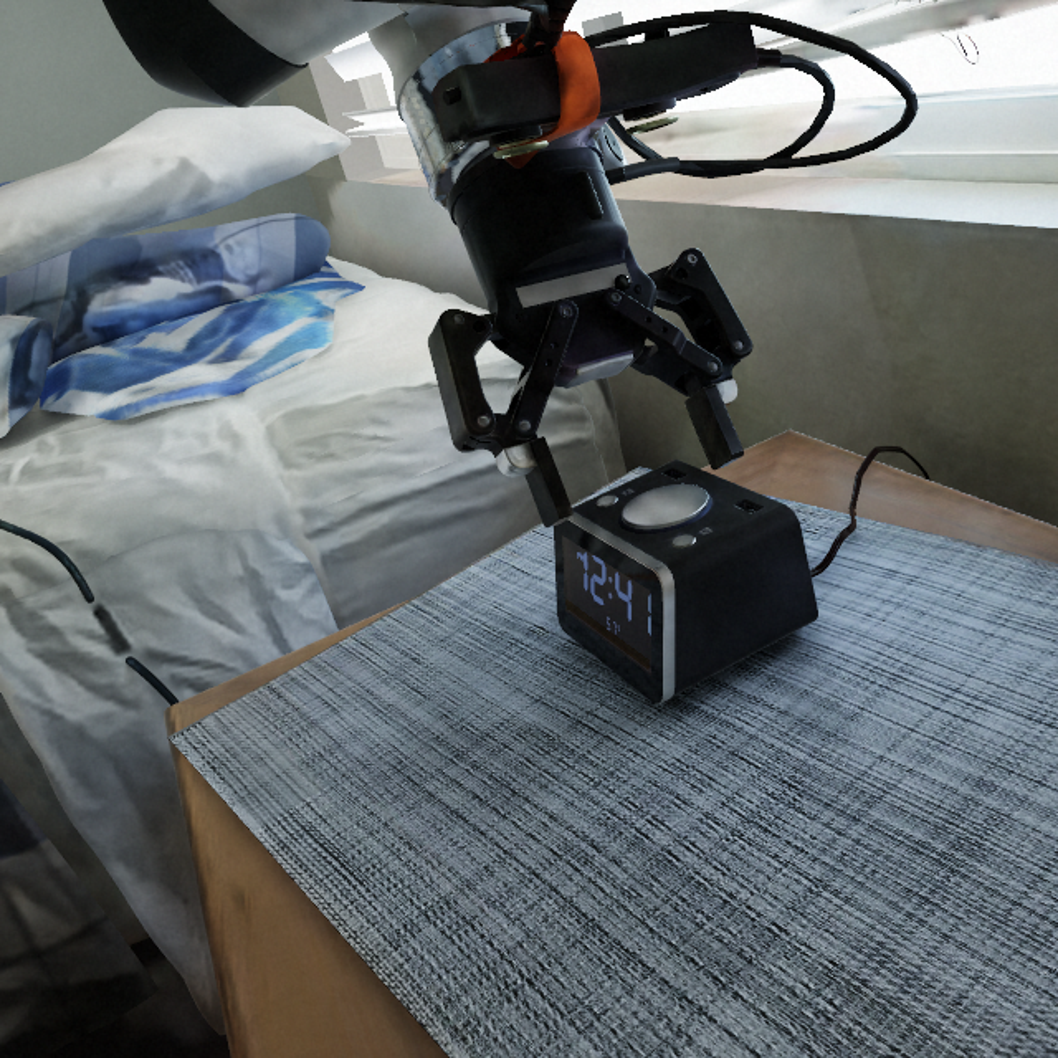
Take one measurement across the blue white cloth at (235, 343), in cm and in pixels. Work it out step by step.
Physical size: about 32.8 cm
Edge pixels: (54, 411), (335, 307)
Size in pixels = sqrt((335 - 54)^2 + (411 - 307)^2) = 300 px
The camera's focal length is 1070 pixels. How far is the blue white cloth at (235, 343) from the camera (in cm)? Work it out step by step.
Distance from the camera = focal length * physical size / size in pixels = 1070 * 32.8 / 300 = 117.0 cm
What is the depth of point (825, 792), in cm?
39.0
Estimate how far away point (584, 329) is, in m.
0.49
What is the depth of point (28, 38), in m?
1.94
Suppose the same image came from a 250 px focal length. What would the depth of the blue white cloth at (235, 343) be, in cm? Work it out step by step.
Distance from the camera = focal length * physical size / size in pixels = 250 * 32.8 / 300 = 27.3 cm
